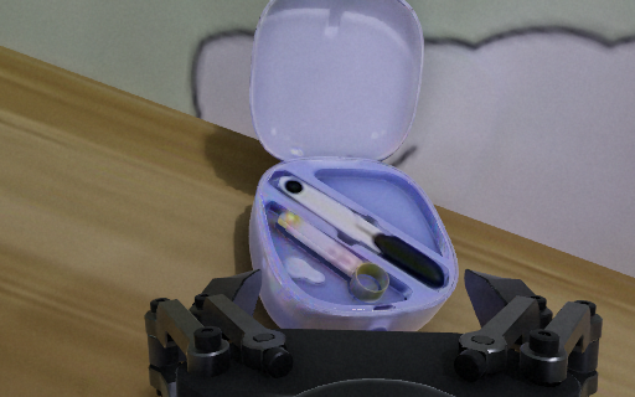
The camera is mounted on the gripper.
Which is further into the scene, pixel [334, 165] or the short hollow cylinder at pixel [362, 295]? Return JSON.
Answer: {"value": "pixel [334, 165]"}
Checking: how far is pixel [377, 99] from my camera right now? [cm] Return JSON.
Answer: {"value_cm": 37.2}
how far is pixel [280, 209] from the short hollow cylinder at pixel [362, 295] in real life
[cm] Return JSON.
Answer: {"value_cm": 7.1}
